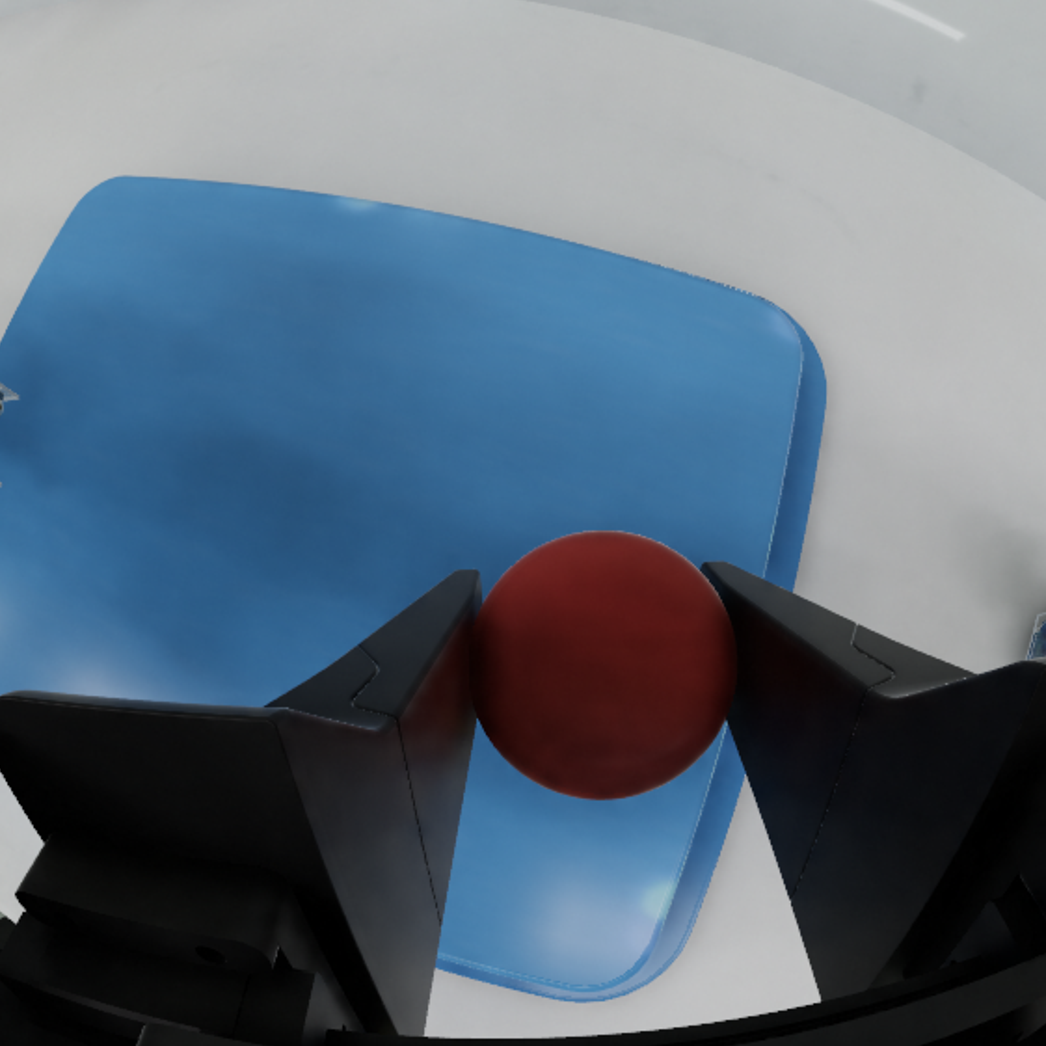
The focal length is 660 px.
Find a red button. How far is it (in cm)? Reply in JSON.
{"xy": [624, 639], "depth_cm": 8.8}
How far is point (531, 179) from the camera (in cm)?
25.1
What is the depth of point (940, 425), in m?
0.232
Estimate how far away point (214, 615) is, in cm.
18.1
